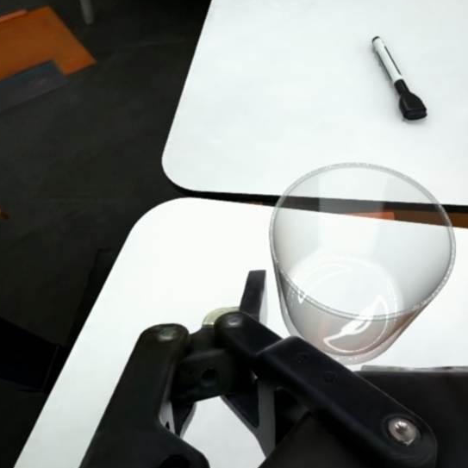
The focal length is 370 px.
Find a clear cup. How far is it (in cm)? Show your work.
Position in the image: (394, 231)
Edges: (285, 326), (416, 181)
Apparent size = √((416 - 285)² + (326 - 181)²) = 195 px
True size ≈ 10.2 cm
Depth = focal length × true size / apparent size = 370 × 10.2 / 195 = 19.4 cm
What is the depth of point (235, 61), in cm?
38.8
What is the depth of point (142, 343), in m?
0.101
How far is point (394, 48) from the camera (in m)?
0.390
